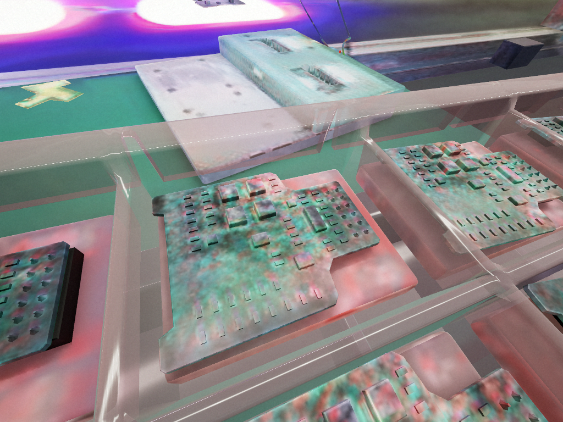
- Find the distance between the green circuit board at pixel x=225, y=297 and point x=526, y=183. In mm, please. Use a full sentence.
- distance from the green circuit board at pixel x=225, y=297 to point x=526, y=183 is roughly 130 mm
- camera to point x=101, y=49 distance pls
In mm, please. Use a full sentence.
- The z-distance from the camera to point x=101, y=49 is 307 mm.
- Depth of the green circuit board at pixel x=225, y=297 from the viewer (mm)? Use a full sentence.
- The green circuit board at pixel x=225, y=297 lies at roughly 60 mm from the camera.
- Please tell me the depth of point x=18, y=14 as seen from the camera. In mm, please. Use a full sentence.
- Point x=18, y=14 appears at a camera distance of 375 mm.
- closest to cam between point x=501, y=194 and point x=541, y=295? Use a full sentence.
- Out of point x=501, y=194 and point x=541, y=295, closest to the camera is point x=541, y=295.
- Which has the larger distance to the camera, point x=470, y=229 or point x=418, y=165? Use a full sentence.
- Of the pair point x=470, y=229 and point x=418, y=165, the one farther out is point x=418, y=165.
